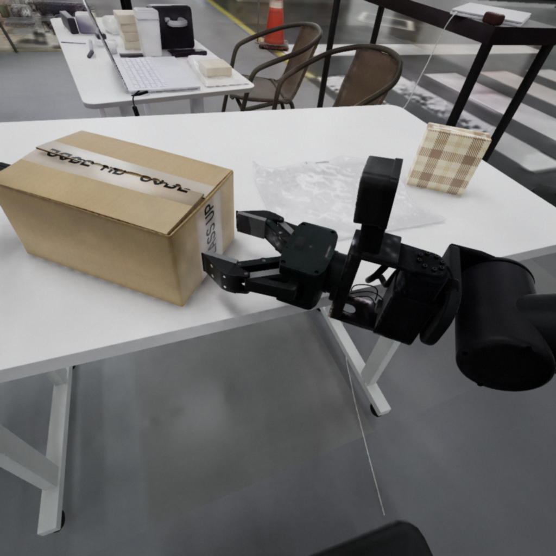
est. distance the chair @ x=370, y=87 to the tall white container @ x=143, y=18 - 107.1 cm
est. distance the beige plaid box @ x=444, y=147 to the brown cardboard carton @ x=160, y=206 - 47.2 cm
est. distance the spot at x=95, y=245 to the laptop @ x=170, y=79 - 109.1 cm
est. distance the spot at x=215, y=383 to the spot at x=376, y=518 - 62.2 cm
